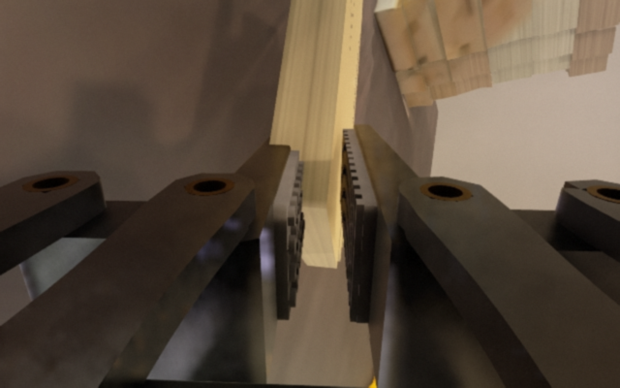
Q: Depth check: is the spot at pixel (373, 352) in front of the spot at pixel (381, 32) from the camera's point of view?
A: yes
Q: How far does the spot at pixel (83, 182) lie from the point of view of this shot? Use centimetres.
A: 4.8 cm
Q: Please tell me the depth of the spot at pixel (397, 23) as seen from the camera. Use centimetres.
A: 54.6 cm
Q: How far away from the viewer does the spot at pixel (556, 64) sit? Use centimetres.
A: 57.8 cm
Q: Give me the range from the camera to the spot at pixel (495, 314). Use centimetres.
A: 2.6 cm
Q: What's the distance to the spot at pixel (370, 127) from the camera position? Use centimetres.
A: 10.1 cm
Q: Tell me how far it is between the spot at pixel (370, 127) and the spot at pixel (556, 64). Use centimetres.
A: 62.3 cm
